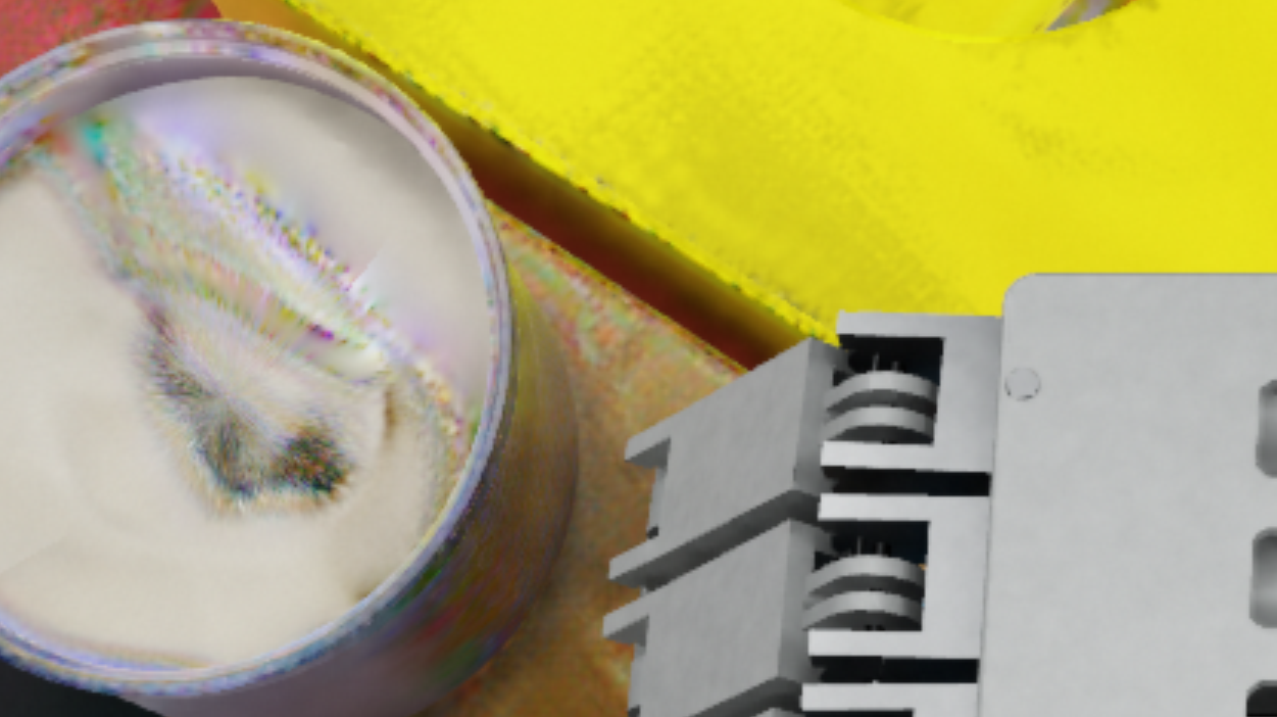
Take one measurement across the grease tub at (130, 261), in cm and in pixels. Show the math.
True size ≈ 12.9 cm
Edge pixels: (112, 695), (328, 46)
Apparent size = √((328 − 112)² + (695 − 46)²) = 684 px
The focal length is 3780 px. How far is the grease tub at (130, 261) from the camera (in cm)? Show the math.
Distance = focal length × true size ÷ apparent size = 3780 × 12.9 ÷ 684 = 71.3 cm
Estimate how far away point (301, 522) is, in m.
0.732
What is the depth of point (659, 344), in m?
0.791
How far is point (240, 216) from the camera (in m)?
0.744
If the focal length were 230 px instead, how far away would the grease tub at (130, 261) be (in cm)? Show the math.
Distance = focal length × true size ÷ apparent size = 230 × 12.9 ÷ 684 = 4.3 cm
